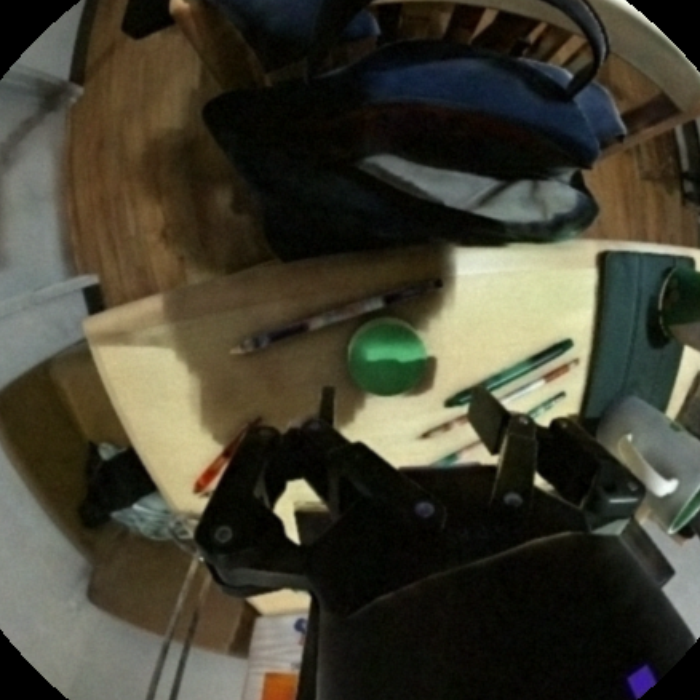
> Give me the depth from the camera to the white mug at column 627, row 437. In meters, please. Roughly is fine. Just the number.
0.20
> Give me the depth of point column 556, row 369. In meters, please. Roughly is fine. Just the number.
0.25
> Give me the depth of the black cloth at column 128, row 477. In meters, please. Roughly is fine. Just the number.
0.60
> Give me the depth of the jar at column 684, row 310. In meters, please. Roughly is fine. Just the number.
0.17
